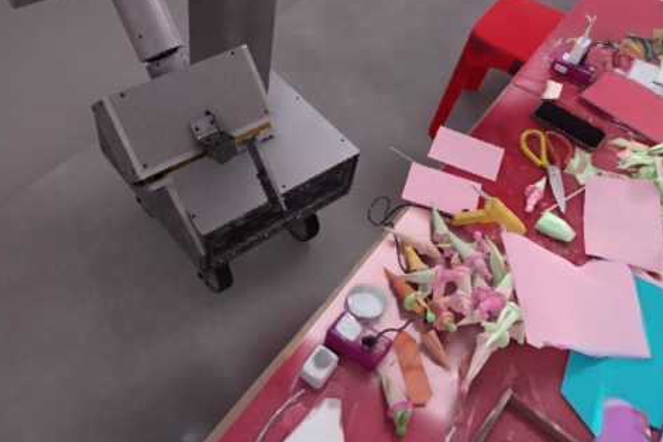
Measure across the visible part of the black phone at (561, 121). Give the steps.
Real size ≈ 16.4 cm
Opposite edges: (536, 107), (600, 144)
Apparent size = sqrt((600 - 536)^2 + (144 - 107)^2) = 74 px
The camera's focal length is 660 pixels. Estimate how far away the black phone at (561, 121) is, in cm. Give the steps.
Depth = focal length * real size / apparent size = 660 * 16.4 / 74 = 146.3 cm
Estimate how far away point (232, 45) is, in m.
1.467
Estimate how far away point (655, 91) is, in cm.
162.4
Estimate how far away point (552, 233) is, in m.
1.291
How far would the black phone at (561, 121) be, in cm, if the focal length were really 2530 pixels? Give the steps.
Depth = focal length * real size / apparent size = 2530 * 16.4 / 74 = 560.7 cm
